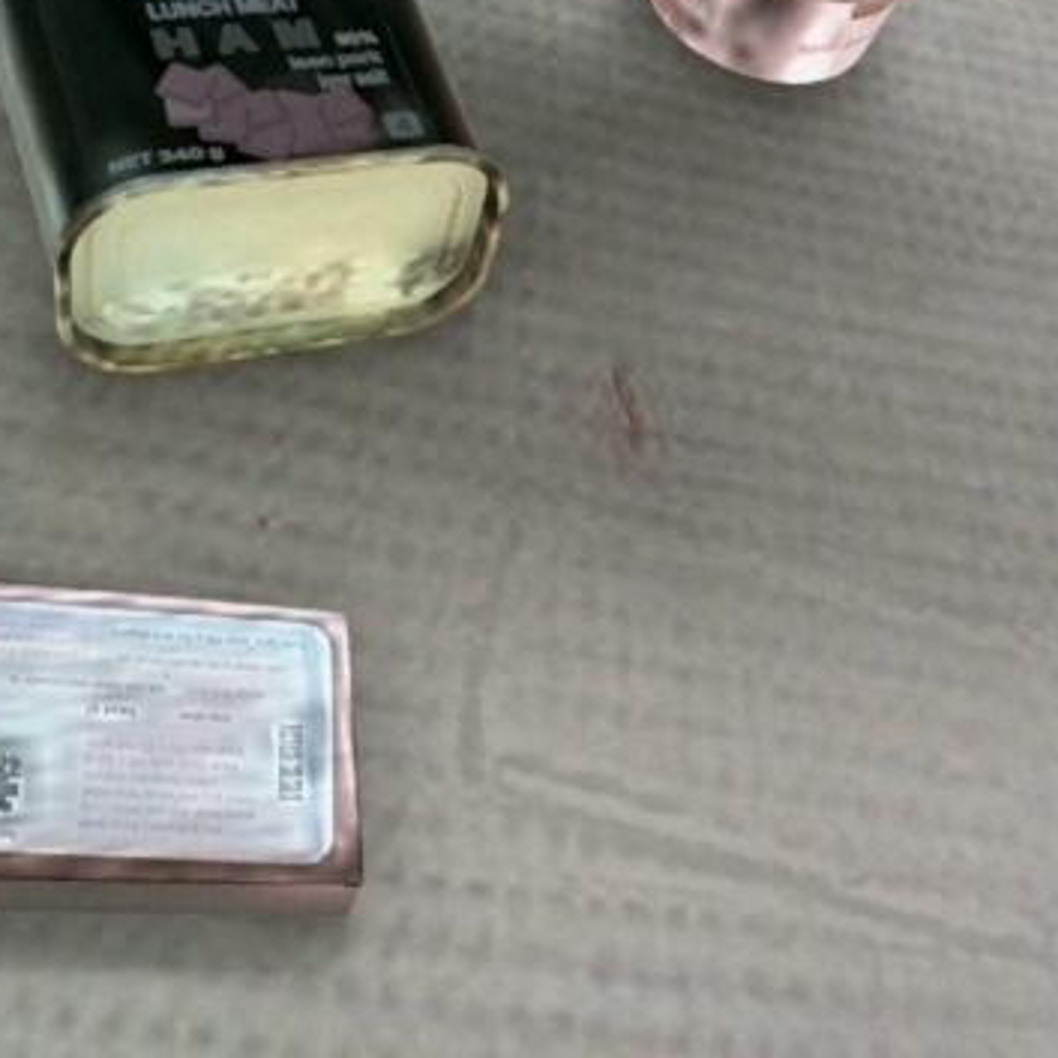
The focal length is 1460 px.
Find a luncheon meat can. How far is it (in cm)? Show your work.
Position in the image: (184, 139)
Opposite edges: (21, 161), (434, 44)
Size in the image = √((434 − 21)² + (161 − 44)²) = 429 px
Physical size ≈ 8.9 cm
Depth = focal length × physical size / size in the image = 1460 × 8.9 / 429 = 30.3 cm
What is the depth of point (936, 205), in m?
0.412
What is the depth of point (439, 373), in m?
0.341
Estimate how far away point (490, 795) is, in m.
0.287
